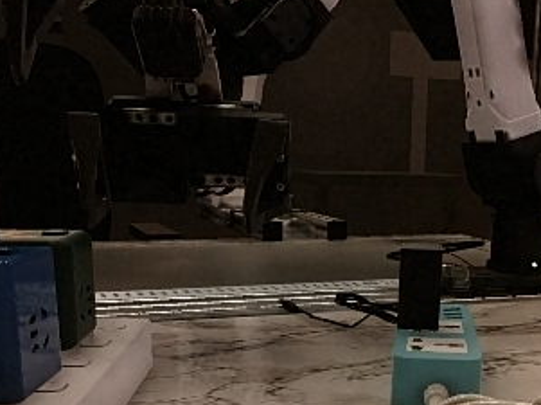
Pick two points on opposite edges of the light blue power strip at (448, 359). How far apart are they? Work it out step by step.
Real size ≈ 4.8 cm
Opposite edges: (392, 359), (481, 359)
Apparent size = 481 − 392 = 89 px
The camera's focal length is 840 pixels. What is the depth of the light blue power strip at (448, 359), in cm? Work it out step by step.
Distance from the camera = focal length × real size / apparent size = 840 × 4.8 / 89 = 45.3 cm
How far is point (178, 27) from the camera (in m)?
0.483
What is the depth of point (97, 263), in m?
0.967
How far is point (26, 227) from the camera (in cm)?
201.1
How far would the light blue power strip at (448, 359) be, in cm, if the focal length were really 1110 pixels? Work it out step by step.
Distance from the camera = focal length × real size / apparent size = 1110 × 4.8 / 89 = 59.9 cm
